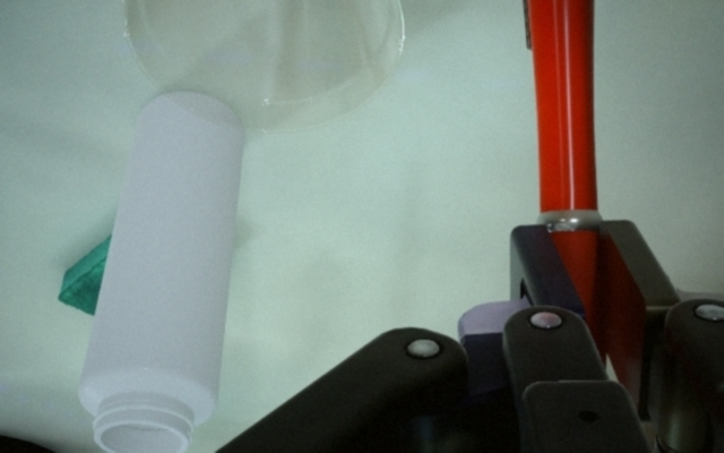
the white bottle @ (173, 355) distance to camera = 32.7 cm
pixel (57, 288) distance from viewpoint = 54.3 cm
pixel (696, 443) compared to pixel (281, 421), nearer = pixel (281, 421)
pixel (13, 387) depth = 64.5 cm
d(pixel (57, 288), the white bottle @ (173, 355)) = 24.8 cm
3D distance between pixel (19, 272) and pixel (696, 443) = 47.8 cm
